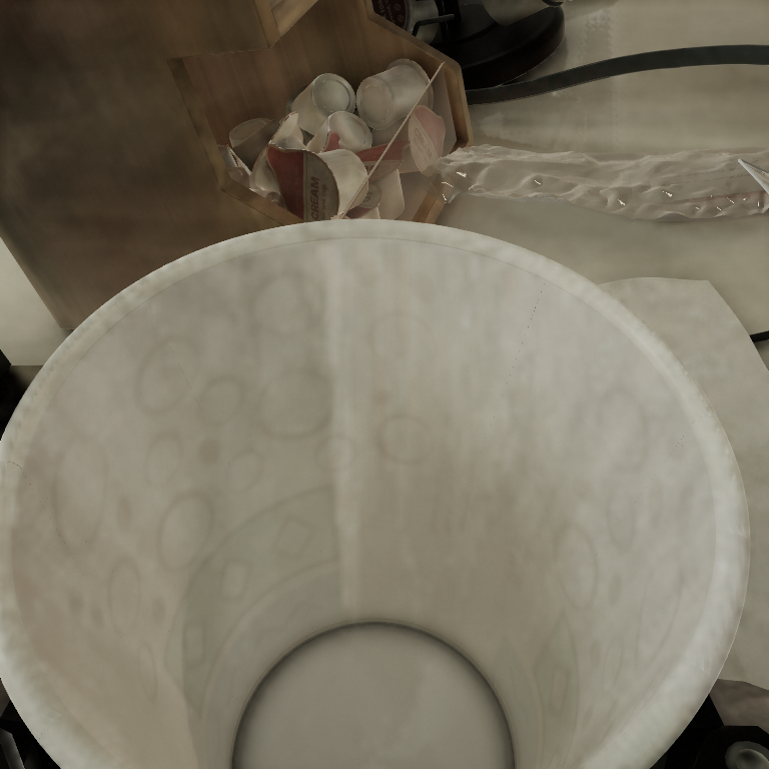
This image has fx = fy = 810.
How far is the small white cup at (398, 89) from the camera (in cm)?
40.5
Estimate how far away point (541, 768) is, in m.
0.145
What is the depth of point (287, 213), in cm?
31.5
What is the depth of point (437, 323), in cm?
13.4
